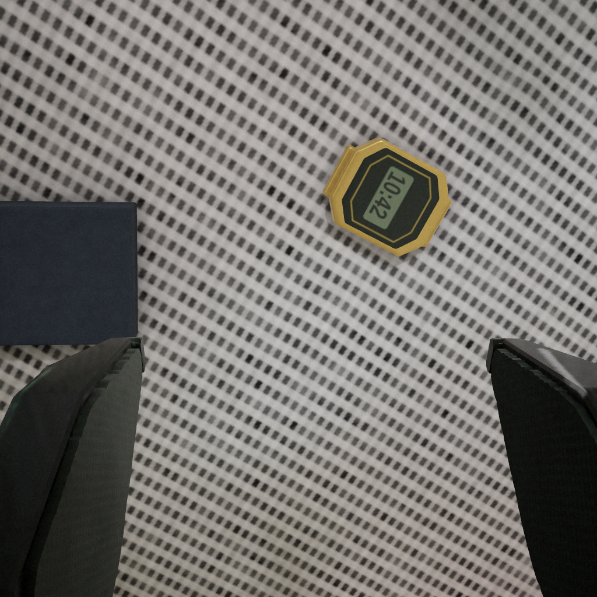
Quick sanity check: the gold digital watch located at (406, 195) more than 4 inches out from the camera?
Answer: Yep.
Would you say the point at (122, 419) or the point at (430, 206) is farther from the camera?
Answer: The point at (430, 206).
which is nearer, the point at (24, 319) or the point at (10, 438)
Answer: The point at (10, 438).
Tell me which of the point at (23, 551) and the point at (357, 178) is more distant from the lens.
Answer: The point at (357, 178).
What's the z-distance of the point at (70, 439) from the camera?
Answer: ~2.8 inches.
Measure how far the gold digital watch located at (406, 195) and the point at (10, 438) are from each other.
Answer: ~7.1 inches.
